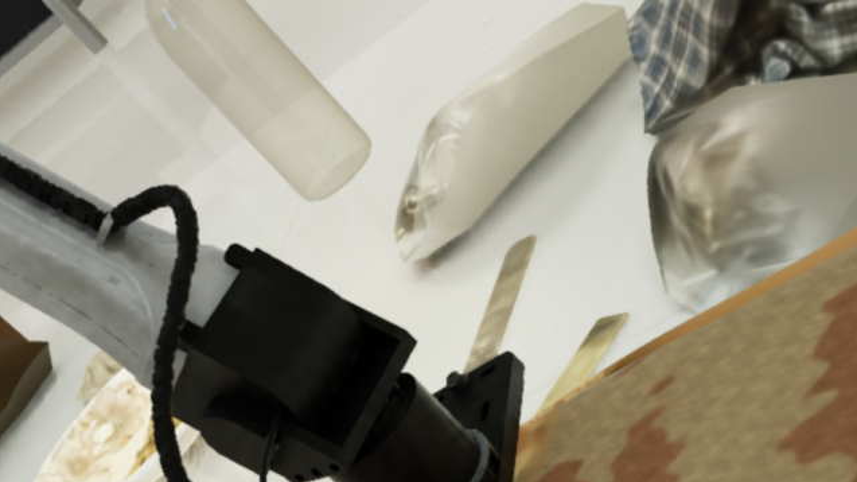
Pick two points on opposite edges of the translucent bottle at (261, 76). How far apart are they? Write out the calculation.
True size ≈ 8.5 cm
Endpoints: (222, 113), (290, 51)
Apparent size = sqrt((290 - 222)^2 + (113 - 51)^2) = 92 px
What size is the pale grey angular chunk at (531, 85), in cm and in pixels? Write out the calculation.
True size ≈ 23.8 cm
Endpoints: (394, 233), (606, 5)
Apparent size = sqrt((606 - 394)^2 + (233 - 5)^2) = 311 px
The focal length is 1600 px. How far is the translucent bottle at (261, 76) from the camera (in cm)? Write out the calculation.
Depth = focal length * true size / apparent size = 1600 * 8.5 / 92 = 147.8 cm
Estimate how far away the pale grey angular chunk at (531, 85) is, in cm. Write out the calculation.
Depth = focal length * true size / apparent size = 1600 * 23.8 / 311 = 122.4 cm
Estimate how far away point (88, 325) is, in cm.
74.5
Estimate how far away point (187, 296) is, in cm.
68.9
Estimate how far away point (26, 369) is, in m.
1.681
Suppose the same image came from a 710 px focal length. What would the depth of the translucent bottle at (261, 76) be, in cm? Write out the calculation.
Depth = focal length * true size / apparent size = 710 * 8.5 / 92 = 65.6 cm
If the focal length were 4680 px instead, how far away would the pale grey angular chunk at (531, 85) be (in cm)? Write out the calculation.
Depth = focal length * true size / apparent size = 4680 * 23.8 / 311 = 358.1 cm
